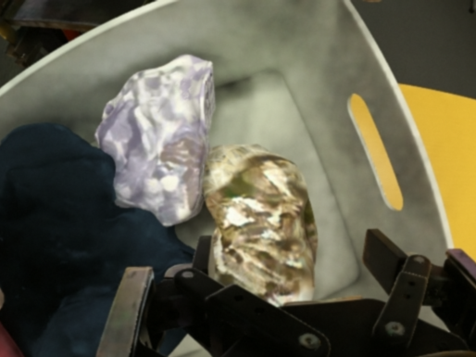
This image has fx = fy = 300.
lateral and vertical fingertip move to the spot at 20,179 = Left 0.179m, then up 0.040m.
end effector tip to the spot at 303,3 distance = 0.186m.
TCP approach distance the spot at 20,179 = 0.012m.
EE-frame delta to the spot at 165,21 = Left 0.078m, then up 0.139m, then forward 0.051m.
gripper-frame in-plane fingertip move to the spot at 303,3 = Right 0.025m, then up 0.165m.
